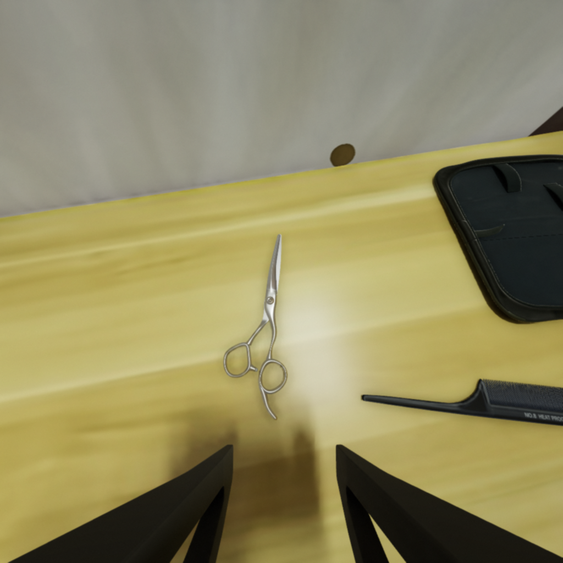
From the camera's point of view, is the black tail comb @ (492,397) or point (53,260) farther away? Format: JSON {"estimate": "point (53,260)"}
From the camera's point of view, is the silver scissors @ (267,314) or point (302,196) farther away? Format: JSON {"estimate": "point (302,196)"}
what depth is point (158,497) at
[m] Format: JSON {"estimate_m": 0.051}
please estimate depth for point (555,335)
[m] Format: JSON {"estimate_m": 0.191}
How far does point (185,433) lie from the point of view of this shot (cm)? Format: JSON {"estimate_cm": 16.4}
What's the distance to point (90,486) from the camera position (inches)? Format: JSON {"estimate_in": 6.0}
